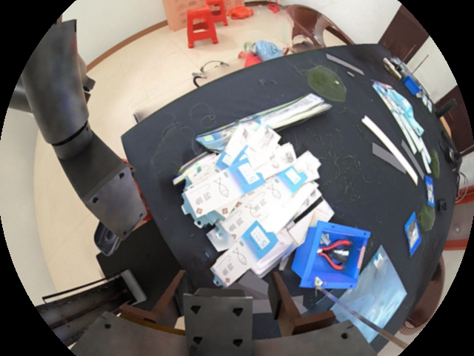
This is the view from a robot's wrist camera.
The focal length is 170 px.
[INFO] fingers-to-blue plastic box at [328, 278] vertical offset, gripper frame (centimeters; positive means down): 11.4
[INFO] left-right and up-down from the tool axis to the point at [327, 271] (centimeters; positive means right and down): [22.2, 13.4]
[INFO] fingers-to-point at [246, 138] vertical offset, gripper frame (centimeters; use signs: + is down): -16.8
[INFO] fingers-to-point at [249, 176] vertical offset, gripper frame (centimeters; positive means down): -9.0
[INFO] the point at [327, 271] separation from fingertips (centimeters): 31.0
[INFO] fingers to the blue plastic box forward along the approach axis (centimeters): 12.1
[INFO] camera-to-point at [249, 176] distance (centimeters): 27.0
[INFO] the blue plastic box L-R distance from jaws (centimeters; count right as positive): 19.2
